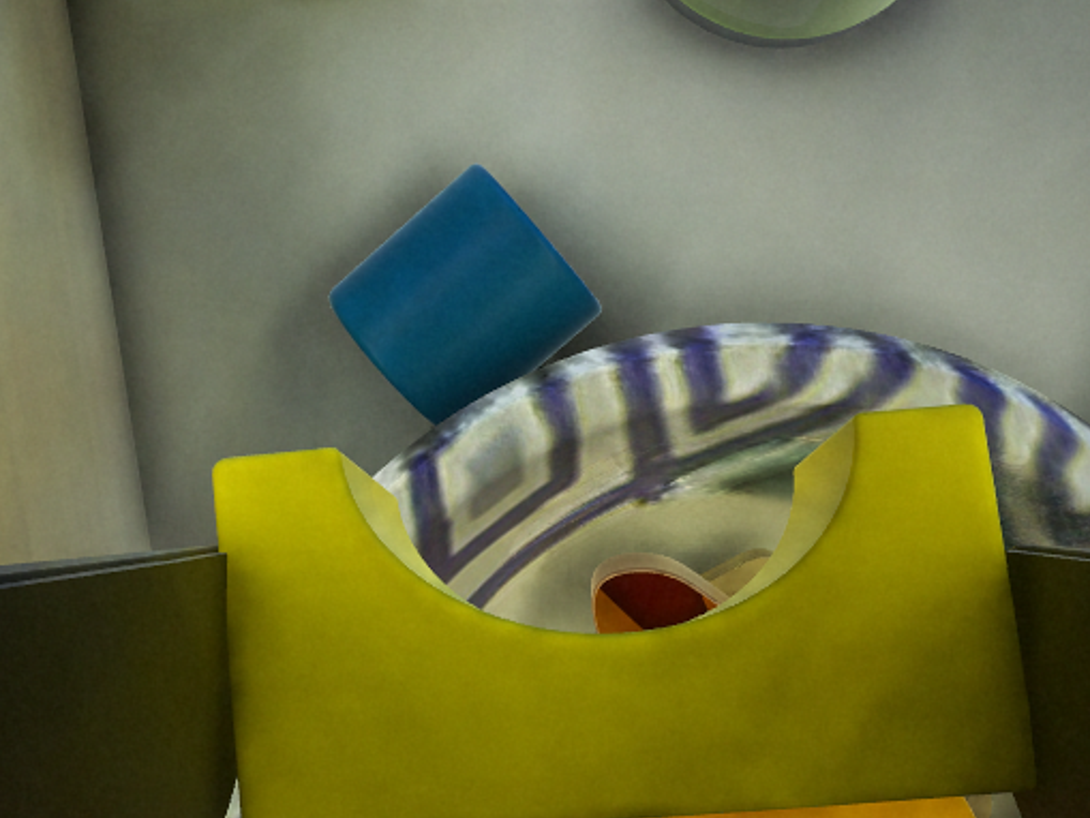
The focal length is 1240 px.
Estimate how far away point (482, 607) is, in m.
0.193
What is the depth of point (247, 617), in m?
0.093
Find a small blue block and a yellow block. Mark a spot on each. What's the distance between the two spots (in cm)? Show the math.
Small blue block: pixel (459, 324), depth ~ 16.9 cm
Yellow block: pixel (427, 731), depth ~ 9.2 cm
Offset across the image ~ 4.1 cm
Depth offset = 16.9 - 9.2 = 7.7 cm
Distance = sqrt(offset across the image**2 + depth offset**2) = sqrt(4.1**2 + 7.7**2) = 8.7 cm
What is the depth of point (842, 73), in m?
0.190
